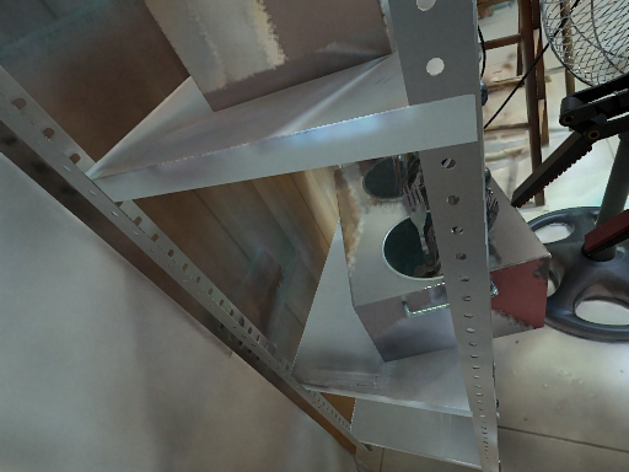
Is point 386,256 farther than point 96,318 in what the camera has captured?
Yes

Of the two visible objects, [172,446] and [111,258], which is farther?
[172,446]

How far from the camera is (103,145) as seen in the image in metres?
0.332

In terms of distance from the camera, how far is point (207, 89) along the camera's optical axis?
251mm

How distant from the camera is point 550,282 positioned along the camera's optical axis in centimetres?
93.7

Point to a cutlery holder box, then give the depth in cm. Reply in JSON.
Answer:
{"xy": [388, 321], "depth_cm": 44.2}

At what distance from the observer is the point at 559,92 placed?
1467mm

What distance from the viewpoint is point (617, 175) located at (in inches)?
27.77

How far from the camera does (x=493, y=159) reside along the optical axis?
1.348 meters

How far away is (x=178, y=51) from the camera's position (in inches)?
9.22

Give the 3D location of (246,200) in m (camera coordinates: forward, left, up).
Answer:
(0.521, 0.103, 0.053)

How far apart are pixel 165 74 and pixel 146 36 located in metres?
0.040

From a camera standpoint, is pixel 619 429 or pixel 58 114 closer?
pixel 58 114

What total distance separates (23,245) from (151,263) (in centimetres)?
18.8

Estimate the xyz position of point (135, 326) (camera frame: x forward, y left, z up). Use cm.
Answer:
(23.9, 12.4, -6.3)

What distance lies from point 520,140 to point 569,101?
4.309ft

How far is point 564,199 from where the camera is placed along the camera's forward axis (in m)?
1.097

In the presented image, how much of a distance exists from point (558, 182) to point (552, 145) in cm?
21.0
